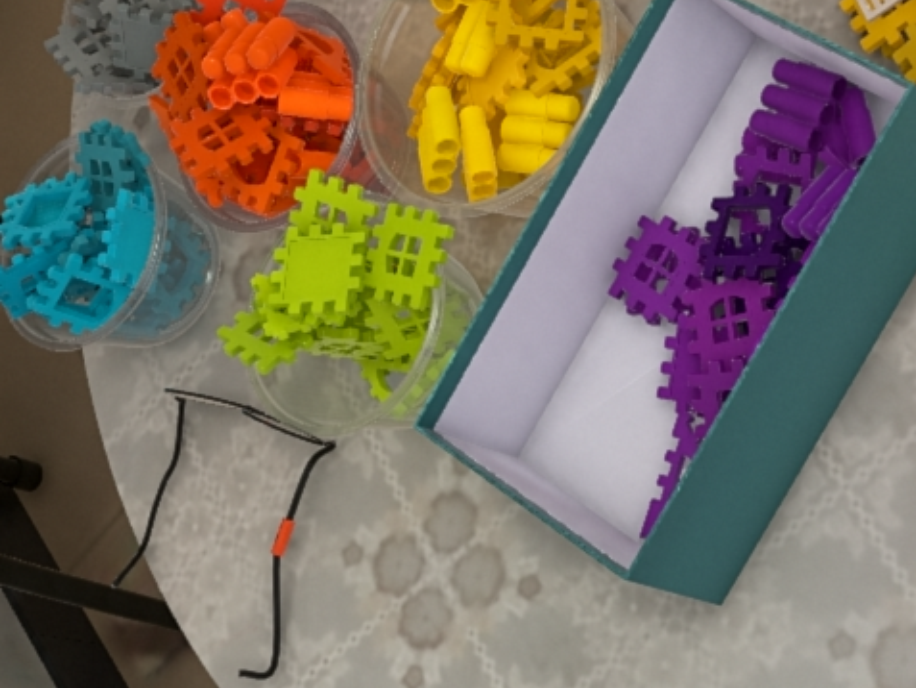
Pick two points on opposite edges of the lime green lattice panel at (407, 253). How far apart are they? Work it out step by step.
Actual size ≈ 5.3 cm
Opposite edges: (395, 303), (418, 210)
Size in the image = √((418 − 395)² + (303 − 210)²) = 96 px
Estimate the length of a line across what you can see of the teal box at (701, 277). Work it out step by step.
Actual size ≈ 29.3 cm
Opposite edges: (555, 529), (837, 46)
Size in the image = √((837 − 555)² + (529 − 46)²) = 559 px
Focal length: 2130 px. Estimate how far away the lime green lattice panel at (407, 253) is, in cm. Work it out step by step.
Distance = focal length × actual size / size in the image = 2130 × 5.3 / 96 = 117.6 cm
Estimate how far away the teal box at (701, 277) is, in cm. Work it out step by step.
Distance = focal length × actual size / size in the image = 2130 × 29.3 / 559 = 111.6 cm
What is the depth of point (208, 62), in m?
1.211
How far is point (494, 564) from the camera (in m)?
1.218
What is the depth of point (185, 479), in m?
1.358
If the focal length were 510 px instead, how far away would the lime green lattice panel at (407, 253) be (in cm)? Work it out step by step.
Distance = focal length × actual size / size in the image = 510 × 5.3 / 96 = 28.2 cm
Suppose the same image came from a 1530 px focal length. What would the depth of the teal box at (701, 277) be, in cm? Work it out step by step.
Distance = focal length × actual size / size in the image = 1530 × 29.3 / 559 = 80.2 cm
